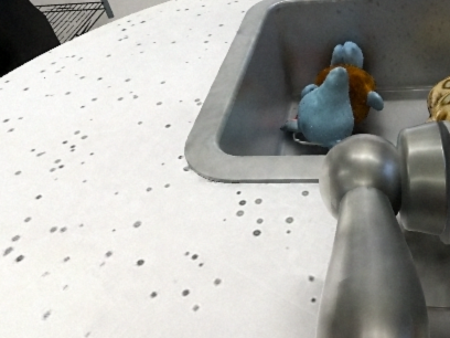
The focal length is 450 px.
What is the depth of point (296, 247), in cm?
15.8
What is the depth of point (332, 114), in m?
0.274
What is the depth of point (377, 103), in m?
0.291
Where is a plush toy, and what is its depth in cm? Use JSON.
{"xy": [335, 99], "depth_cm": 27.2}
